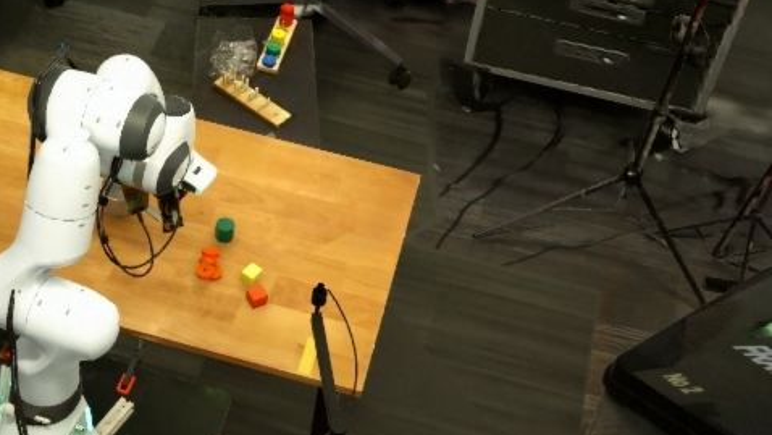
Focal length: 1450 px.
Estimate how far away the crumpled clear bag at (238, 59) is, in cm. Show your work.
Physical span: about 11.1 cm
Opposite edges: (215, 48), (253, 67)
Span in the image = sqrt((253 - 215)^2 + (67 - 48)^2) = 42 px
Depth = focal length * physical span / span in the image = 1450 * 11.1 / 42 = 383.2 cm
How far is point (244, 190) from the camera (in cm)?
310.1
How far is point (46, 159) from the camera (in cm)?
215.6
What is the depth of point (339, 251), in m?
2.998
